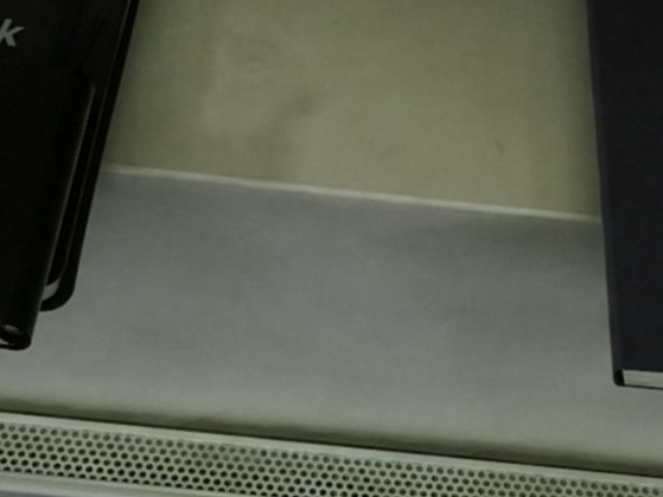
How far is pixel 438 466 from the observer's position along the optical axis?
60.4cm

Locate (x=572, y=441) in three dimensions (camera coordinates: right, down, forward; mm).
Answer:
(117, 94, 601)

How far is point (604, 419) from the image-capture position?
0.581 m

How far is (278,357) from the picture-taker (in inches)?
22.14

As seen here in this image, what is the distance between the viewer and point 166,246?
0.502m

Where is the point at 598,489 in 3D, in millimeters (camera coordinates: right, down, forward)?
(130, 117, 601)

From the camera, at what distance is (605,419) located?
1.907 ft

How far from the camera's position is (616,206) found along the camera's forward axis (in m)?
0.454

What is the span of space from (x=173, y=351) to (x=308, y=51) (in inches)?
5.96

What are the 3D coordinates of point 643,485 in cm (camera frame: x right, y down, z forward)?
(15.3, 11.6, 60.3)

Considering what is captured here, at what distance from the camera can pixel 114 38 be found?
481mm

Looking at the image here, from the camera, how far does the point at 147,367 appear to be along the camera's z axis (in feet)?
1.898

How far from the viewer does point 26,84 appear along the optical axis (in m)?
0.438
